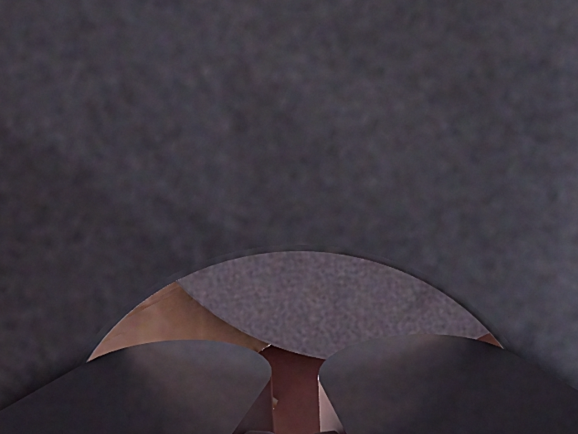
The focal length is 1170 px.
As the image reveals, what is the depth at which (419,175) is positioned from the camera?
0.118 metres

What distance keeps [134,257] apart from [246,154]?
0.053 ft

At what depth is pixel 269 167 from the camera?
0.119 meters

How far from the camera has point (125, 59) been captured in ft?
0.382

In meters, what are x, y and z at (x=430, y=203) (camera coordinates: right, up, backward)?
(0.014, 0.001, -0.119)

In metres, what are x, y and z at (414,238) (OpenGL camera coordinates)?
(0.013, -0.002, -0.120)

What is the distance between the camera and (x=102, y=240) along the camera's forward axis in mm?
121

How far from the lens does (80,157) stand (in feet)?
0.391

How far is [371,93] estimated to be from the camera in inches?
4.58

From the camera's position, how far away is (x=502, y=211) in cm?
11.9

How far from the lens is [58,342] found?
0.124 metres

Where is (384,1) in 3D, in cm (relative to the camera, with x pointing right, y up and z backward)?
(0.9, 2.1, -11.4)

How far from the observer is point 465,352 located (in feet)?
0.397
